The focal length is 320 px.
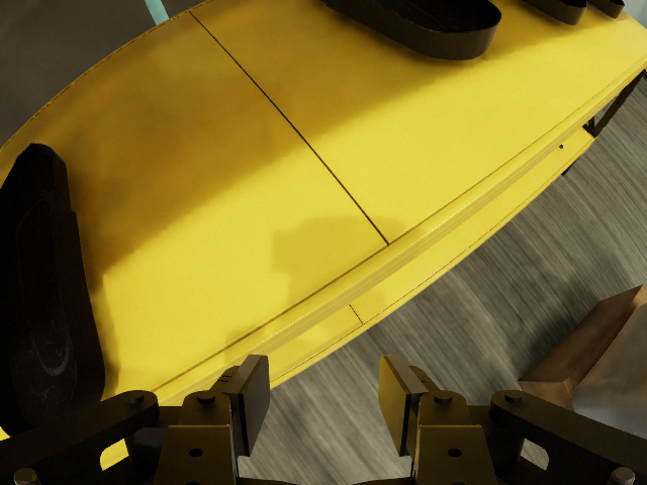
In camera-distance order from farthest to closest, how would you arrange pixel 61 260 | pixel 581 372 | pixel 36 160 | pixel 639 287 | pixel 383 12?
pixel 639 287
pixel 581 372
pixel 36 160
pixel 383 12
pixel 61 260

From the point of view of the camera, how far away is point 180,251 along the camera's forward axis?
211 millimetres

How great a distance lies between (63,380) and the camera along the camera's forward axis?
0.174 m

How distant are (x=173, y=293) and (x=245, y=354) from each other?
0.220 ft

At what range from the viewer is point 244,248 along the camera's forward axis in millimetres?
208

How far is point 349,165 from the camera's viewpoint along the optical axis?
22.6 cm

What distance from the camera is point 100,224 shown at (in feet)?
0.748

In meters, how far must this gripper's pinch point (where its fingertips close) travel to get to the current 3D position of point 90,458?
0.083

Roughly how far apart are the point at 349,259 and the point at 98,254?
0.204 m

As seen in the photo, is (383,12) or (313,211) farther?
(383,12)

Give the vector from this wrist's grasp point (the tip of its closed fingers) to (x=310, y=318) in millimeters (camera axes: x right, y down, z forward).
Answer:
(-9, -2, 95)

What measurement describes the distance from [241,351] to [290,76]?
0.794 ft

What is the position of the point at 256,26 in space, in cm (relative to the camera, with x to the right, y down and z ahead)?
(-8.2, -26.3, 31.8)

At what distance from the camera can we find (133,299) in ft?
0.657

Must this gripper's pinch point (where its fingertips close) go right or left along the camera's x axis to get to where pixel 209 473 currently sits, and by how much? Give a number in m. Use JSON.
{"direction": "left", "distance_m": 0.017}

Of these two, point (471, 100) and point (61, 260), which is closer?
point (61, 260)

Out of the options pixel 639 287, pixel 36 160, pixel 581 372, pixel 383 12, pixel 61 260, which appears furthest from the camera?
pixel 639 287

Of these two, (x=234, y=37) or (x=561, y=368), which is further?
(x=561, y=368)

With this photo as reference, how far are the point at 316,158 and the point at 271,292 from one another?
4.12 inches

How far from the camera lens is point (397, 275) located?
0.609 metres

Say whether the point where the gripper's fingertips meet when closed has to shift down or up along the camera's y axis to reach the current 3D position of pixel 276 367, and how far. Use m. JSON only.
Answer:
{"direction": "down", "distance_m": 0.183}

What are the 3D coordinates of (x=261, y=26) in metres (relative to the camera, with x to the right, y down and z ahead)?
(-0.075, -0.261, 0.316)

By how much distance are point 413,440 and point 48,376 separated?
0.278 m

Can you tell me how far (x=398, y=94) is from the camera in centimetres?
25.1

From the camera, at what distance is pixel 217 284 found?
0.200 metres

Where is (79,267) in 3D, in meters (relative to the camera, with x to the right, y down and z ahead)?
(-0.184, 0.019, 0.189)

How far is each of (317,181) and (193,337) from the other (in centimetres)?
13.7
